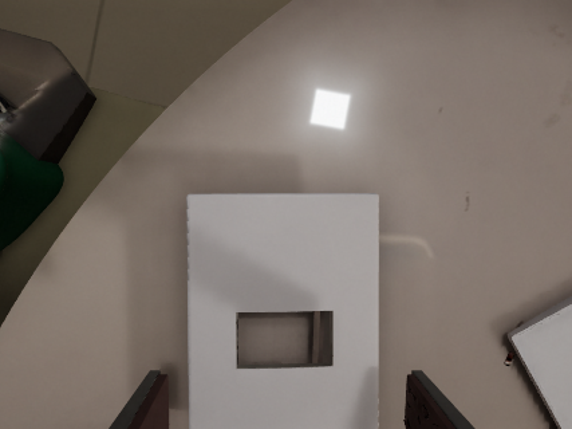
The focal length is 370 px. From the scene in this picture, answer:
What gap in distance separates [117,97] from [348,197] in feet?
1.61

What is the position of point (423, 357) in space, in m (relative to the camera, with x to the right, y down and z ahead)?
(0.068, 0.071, 0.186)

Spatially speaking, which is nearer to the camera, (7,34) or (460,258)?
(460,258)

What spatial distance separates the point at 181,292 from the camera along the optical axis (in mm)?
180

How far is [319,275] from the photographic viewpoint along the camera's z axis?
15.2cm

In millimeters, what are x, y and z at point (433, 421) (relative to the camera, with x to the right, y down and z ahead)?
(41, 58, 105)

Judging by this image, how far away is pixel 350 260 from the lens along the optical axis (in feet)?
0.50

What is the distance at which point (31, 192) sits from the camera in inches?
18.14

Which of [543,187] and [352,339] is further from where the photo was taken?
[543,187]

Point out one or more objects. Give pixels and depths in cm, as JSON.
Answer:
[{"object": "white cover plate", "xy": [327, 252], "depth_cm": 15.2}]

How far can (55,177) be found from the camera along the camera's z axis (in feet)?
1.64

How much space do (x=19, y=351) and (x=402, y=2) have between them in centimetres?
25.9

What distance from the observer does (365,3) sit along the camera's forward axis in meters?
0.18

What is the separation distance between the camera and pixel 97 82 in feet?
3.07

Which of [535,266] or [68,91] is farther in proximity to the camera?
[68,91]

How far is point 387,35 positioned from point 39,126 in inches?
18.70

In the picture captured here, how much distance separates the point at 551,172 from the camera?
189 mm

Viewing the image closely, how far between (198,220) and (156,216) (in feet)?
0.14
